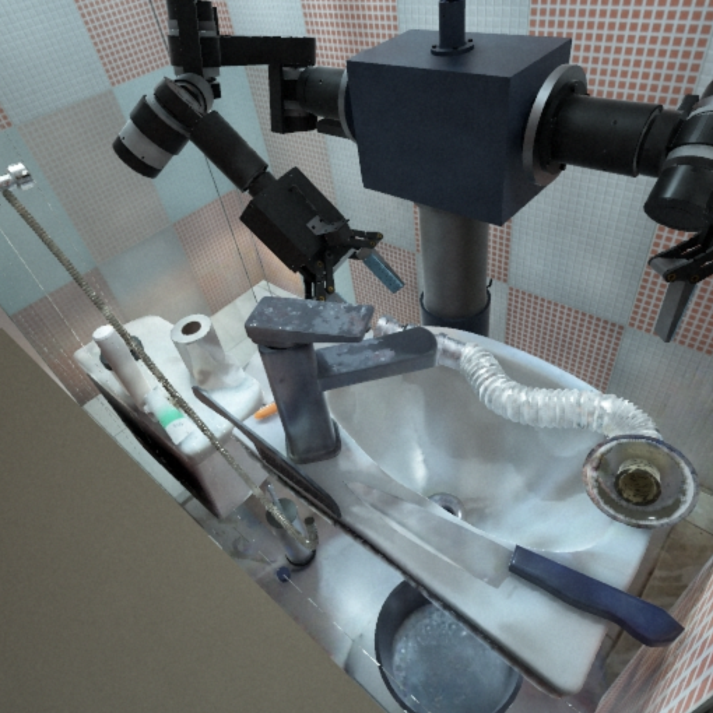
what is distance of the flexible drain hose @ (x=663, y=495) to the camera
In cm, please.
47.4 cm, roughly.
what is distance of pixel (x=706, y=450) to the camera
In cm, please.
152.0 cm, roughly.
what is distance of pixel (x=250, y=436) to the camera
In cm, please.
56.5 cm, roughly.
